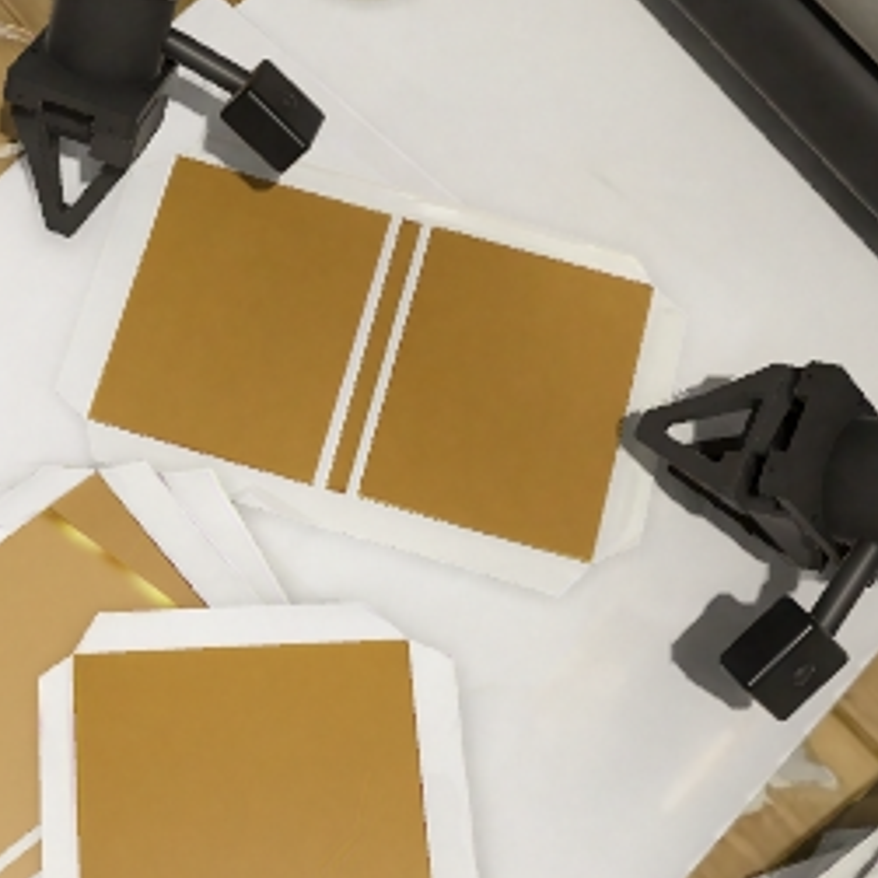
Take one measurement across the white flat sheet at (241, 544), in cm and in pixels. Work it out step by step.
Actual size ≈ 8.2 cm
Opposite edges: (184, 472), (290, 604)
Size in the image = √((290 - 184)² + (604 - 472)²) = 169 px
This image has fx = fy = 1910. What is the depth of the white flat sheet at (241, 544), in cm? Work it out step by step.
Depth = focal length × actual size / size in the image = 1910 × 8.2 / 169 = 92.7 cm
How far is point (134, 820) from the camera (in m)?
0.848
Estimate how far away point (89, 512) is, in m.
0.910
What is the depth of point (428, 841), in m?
0.850
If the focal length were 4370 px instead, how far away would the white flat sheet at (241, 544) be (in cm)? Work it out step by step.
Depth = focal length × actual size / size in the image = 4370 × 8.2 / 169 = 212.0 cm
